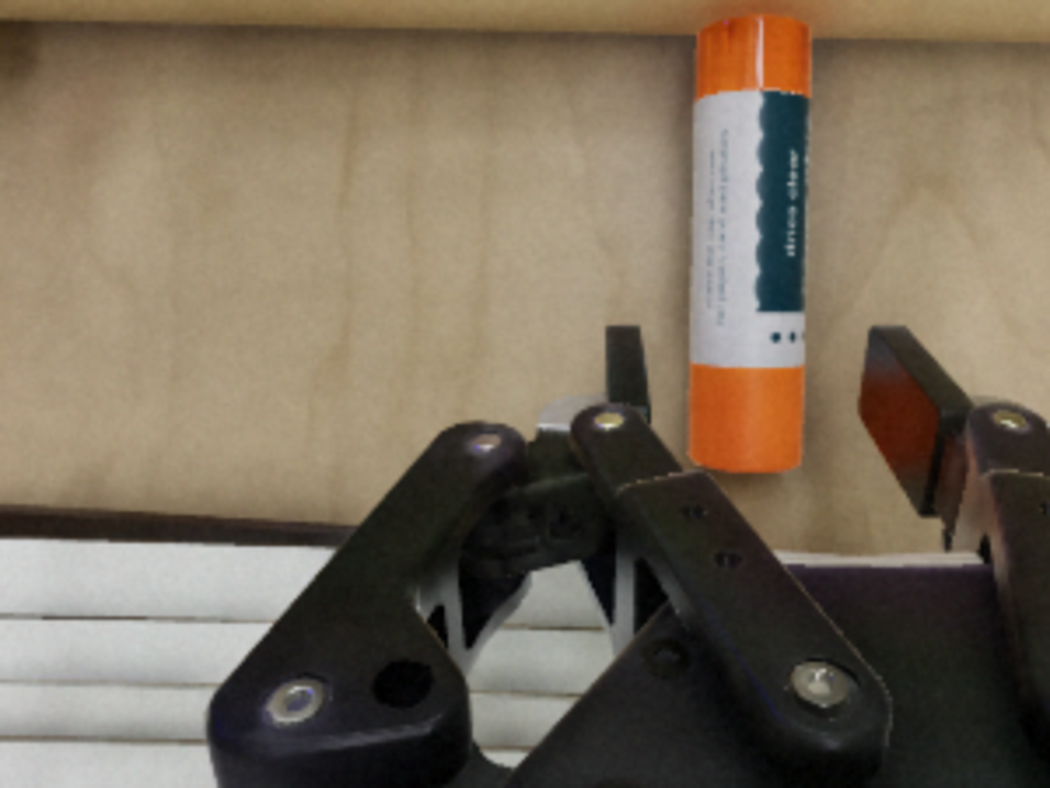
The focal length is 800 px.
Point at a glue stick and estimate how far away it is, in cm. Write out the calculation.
Pixel: (736, 71)
Endpoints: (747, 367), (754, 14)
Size in the image = √((754 − 747)² + (367 − 14)²) = 353 px
Physical size ≈ 7.8 cm
Depth = focal length × physical size / size in the image = 800 × 7.8 / 353 = 17.7 cm
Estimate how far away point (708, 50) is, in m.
0.183
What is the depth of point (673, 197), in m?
0.205
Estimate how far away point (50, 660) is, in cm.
19.5
